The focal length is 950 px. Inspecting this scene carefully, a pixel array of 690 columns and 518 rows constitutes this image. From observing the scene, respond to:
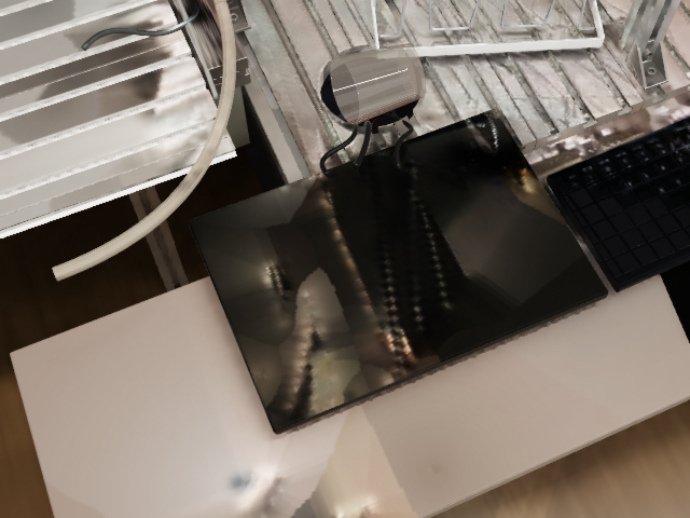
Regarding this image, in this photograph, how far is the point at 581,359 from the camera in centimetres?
82.8

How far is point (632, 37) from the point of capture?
0.95 meters

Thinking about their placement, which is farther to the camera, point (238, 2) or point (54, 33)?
point (238, 2)

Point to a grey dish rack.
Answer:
(452, 49)

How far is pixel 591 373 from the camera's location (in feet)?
2.70

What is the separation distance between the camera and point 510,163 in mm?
892

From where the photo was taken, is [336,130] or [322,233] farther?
[336,130]

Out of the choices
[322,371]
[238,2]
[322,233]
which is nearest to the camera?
[322,371]

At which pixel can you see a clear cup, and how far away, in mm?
(367, 84), 908 mm

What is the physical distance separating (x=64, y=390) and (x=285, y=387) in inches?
7.67

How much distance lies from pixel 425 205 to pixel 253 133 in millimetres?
672

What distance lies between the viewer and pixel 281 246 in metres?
0.85

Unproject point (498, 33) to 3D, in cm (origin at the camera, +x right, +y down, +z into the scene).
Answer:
(15.9, -23.3, 98.0)

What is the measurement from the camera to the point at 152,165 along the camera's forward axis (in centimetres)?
82.2

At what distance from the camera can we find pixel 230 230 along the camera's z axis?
0.86 m

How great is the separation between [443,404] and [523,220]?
0.18m

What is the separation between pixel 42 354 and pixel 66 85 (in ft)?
0.80

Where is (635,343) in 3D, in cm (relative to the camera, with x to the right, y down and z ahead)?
(25.6, 7.5, 83.5)

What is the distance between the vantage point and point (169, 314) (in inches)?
33.47

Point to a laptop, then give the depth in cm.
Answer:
(281, 263), 84.4 cm
